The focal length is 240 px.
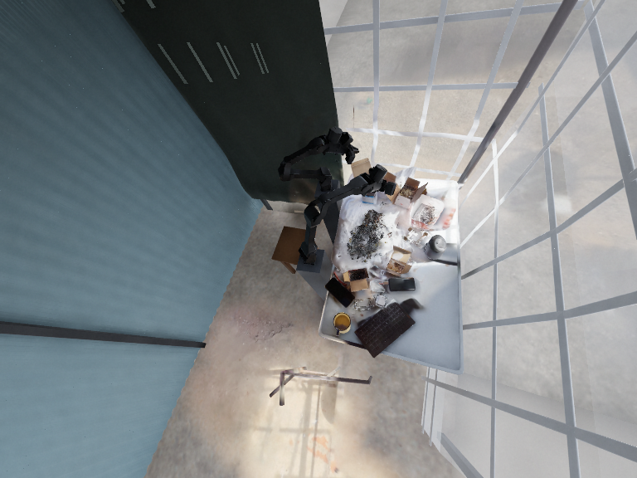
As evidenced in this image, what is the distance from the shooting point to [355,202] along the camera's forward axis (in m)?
1.485

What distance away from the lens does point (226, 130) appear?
180.1 cm

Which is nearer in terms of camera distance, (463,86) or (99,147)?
(463,86)

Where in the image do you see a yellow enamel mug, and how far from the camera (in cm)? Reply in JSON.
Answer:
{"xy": [340, 324], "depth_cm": 119.1}

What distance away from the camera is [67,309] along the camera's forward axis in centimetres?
123.5

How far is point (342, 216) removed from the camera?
57.51 inches

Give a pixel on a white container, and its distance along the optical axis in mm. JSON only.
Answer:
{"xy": [434, 202], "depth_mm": 1329}

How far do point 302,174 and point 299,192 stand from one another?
0.813 metres

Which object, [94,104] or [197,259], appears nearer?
[94,104]

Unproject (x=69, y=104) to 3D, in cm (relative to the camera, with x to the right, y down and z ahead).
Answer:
(-113.2, -61.2, 110.8)

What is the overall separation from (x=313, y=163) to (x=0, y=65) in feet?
4.855

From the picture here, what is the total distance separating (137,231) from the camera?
1.495m

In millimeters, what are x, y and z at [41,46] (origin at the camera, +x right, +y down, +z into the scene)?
(-1145, -796, 1007)

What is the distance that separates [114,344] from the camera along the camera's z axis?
1.477m

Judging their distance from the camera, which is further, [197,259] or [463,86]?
[197,259]

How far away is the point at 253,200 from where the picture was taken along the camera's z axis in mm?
2578

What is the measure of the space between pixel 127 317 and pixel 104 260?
402 millimetres

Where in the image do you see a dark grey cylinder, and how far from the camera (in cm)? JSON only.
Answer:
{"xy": [431, 252], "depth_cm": 117.0}

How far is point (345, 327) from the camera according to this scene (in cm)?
118.0

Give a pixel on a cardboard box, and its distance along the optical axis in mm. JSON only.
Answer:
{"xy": [405, 202], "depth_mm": 1353}

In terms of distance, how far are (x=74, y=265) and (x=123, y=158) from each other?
0.617 meters

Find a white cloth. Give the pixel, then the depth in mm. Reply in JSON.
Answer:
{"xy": [348, 213], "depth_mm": 1460}
